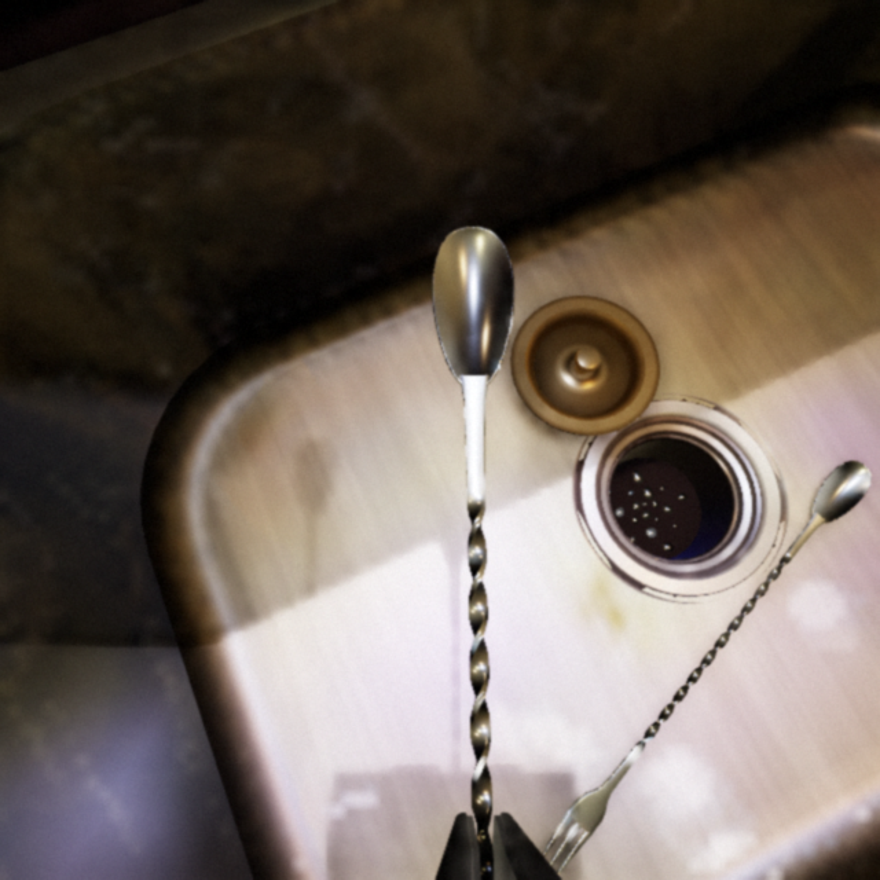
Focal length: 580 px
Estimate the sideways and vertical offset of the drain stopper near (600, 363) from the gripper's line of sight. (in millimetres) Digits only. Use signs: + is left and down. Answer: [-82, -15]
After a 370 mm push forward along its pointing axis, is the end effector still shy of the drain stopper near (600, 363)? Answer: No.
